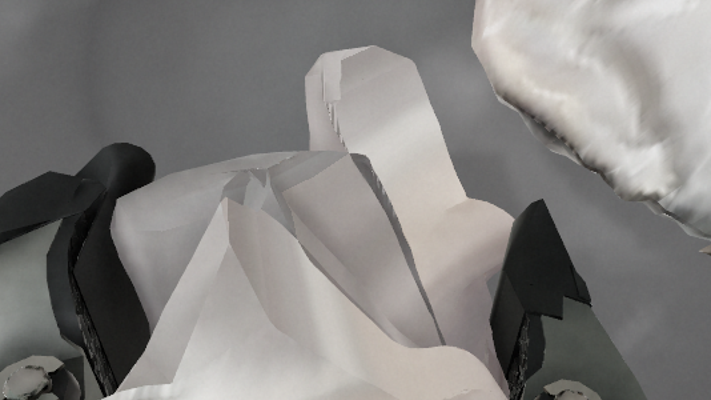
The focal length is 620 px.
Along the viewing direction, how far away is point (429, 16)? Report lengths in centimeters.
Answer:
Roughly 18.2 centimeters
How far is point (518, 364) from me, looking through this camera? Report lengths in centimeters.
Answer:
Roughly 11.0 centimeters
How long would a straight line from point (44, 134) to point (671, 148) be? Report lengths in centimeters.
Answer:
Roughly 18.9 centimeters
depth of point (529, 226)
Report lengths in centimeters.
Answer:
Roughly 11.9 centimeters
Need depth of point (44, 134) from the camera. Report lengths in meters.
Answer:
Roughly 0.210 meters
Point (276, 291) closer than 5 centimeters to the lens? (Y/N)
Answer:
N
